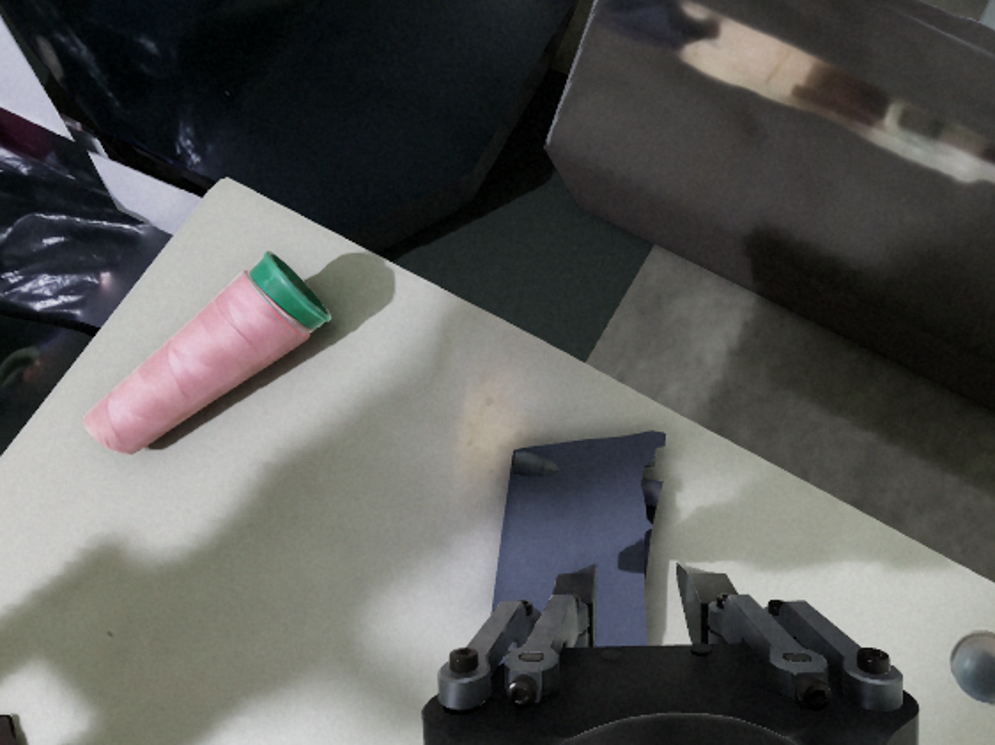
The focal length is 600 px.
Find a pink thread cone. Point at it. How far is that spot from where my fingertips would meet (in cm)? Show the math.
Where the fingertips would meet: pixel (637, 572), depth ≈ 23.0 cm
Pink thread cone: pixel (151, 397), depth ≈ 25.5 cm
Ahead = object depth - fingertip depth = 25.5 - 23.0 = 2.5 cm
Right of the fingertips ≈ -20.3 cm
Down from the fingertips ≈ -6.8 cm
Distance = √(ahead² + right² + down²) = √(2.5² + (-20.3)² + (-6.8)²) = 21.6 cm
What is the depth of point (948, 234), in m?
0.852
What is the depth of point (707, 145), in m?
0.929
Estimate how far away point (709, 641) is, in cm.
16.4
